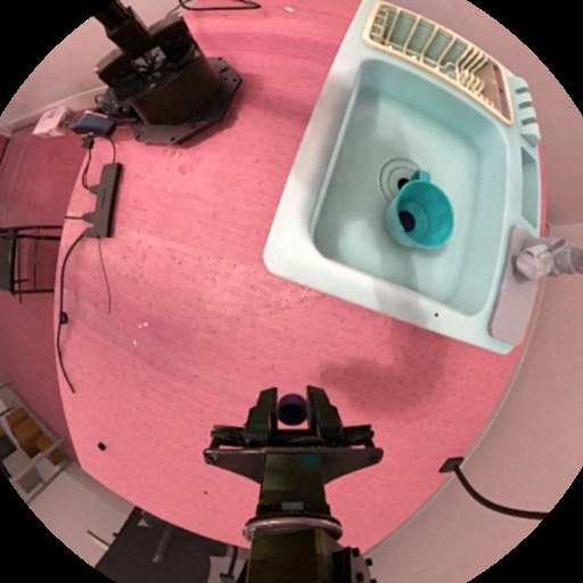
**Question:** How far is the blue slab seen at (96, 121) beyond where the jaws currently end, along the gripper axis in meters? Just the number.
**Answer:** 0.036

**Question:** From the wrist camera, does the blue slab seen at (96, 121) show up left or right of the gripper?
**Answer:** left

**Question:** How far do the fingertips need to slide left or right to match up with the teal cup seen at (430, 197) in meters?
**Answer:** 0.132 right

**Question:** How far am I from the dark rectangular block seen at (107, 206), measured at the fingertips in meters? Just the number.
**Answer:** 0.316

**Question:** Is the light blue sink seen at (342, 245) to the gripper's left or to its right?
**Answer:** right

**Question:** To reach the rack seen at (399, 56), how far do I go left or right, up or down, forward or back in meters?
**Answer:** 0.108 right / 0.322 up / 0.014 forward

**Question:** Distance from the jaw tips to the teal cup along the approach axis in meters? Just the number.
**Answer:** 0.043

